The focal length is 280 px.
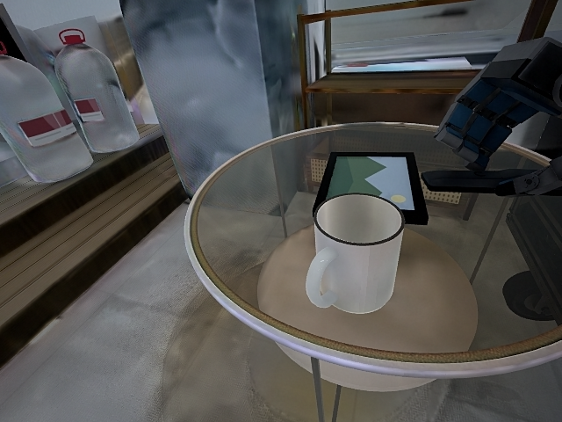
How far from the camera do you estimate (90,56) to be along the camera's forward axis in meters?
1.309

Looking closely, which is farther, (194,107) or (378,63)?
(378,63)

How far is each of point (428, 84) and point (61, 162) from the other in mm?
1481

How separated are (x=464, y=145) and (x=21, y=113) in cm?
147.4

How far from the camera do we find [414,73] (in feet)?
3.594

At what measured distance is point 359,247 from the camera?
0.744 feet

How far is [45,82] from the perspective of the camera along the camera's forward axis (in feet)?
3.798

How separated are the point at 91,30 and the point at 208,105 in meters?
1.098

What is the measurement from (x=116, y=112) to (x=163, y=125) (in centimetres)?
49.2

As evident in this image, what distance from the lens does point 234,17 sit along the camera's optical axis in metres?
0.826

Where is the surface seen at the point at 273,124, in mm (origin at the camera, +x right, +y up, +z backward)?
(-26, 306, -1003)

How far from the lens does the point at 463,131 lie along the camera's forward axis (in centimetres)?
41.6

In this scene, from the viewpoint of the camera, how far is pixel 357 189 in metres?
0.447

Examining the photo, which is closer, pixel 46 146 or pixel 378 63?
pixel 46 146

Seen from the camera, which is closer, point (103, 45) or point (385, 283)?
point (385, 283)

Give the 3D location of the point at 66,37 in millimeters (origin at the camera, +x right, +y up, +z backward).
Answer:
(-986, 797, -1301)

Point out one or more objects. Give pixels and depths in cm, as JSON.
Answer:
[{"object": "white mug", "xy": [365, 236], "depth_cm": 31.0}, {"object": "large water bottle", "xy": [47, 156], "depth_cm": 119.1}]

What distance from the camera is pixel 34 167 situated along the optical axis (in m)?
1.202
